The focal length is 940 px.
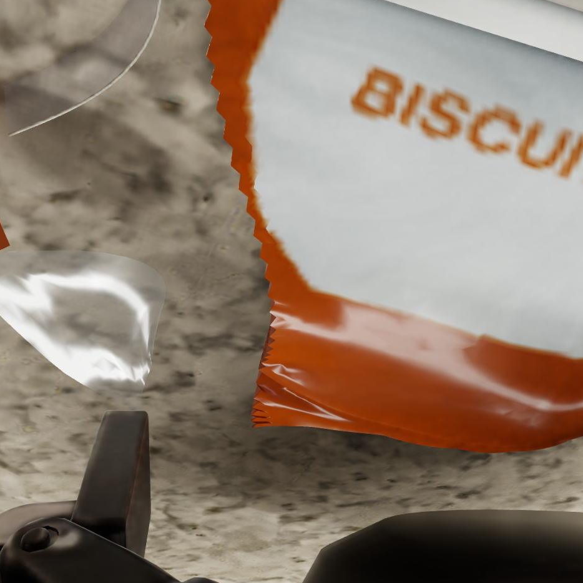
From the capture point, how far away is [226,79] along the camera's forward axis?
152 mm

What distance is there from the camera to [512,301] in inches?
6.16

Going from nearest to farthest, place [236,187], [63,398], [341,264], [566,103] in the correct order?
[566,103]
[341,264]
[236,187]
[63,398]

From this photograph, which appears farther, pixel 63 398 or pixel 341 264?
pixel 63 398

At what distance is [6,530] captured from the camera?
0.397ft

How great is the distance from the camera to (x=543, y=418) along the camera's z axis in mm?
171

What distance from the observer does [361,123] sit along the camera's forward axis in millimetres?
150

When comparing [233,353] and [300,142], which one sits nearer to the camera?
[300,142]

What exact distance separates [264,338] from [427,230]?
0.338 feet

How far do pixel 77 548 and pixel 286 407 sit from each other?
0.084 metres

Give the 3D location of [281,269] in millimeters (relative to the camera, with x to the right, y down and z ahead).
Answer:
(-2, -4, 163)

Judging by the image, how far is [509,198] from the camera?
0.482 ft

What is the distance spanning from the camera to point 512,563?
8.36 inches

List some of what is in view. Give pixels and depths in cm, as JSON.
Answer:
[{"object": "clear plastic scrap", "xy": [57, 289], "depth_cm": 18.0}]

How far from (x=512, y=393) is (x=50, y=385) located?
0.150m

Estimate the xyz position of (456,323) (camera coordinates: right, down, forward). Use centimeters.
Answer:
(2.8, 0.5, 16.1)

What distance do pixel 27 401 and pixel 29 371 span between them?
18 millimetres

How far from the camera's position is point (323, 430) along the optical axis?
0.965 ft
